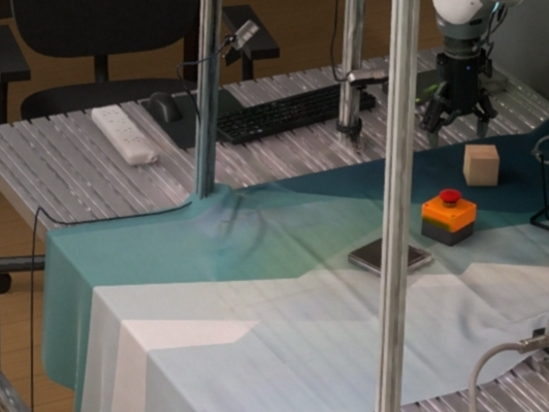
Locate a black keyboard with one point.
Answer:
[230, 130]

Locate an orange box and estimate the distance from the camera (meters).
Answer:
(453, 217), 4.390 meters

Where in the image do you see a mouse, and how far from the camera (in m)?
[156,105], 4.868 m

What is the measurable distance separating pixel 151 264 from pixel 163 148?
1.613 ft

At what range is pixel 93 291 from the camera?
424.2 cm

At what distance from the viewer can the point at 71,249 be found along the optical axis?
4.359 metres

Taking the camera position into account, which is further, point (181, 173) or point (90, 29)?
point (90, 29)

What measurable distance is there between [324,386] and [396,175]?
616 millimetres

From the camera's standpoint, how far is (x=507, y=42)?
16.964 ft

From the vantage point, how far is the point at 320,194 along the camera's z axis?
15.060 ft

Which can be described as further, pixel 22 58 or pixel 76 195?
pixel 22 58

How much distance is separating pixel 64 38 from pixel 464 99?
1.500m

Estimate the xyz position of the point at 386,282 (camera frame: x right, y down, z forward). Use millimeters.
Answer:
(172, 117, 3579)

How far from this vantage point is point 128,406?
4182 mm

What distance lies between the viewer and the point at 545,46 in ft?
16.515

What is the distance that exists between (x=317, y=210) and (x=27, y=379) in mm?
1115

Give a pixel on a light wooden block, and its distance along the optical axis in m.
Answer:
(484, 167), 4.629 m

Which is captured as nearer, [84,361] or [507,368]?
[507,368]

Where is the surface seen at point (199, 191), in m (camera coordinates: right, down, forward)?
(-0.144, -0.028, 4.487)

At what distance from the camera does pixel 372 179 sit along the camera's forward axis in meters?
4.657

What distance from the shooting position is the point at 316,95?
4.950 m

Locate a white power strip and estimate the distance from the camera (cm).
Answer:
[130, 151], 466.7 cm
